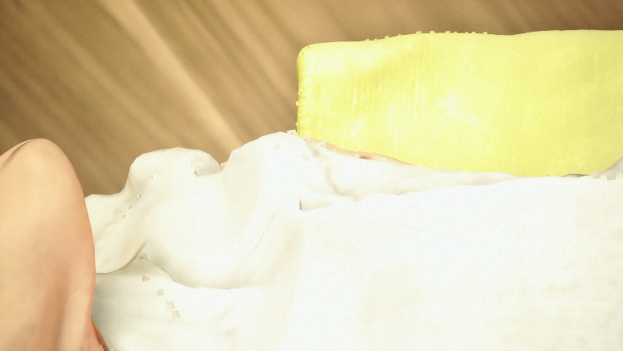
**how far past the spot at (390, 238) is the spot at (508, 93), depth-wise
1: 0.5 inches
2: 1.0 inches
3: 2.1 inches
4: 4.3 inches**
4: 4.3 inches

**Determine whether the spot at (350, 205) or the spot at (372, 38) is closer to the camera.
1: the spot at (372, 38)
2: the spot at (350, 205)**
2: the spot at (350, 205)

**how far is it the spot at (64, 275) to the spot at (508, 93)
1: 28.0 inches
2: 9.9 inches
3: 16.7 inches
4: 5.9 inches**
4: 5.9 inches

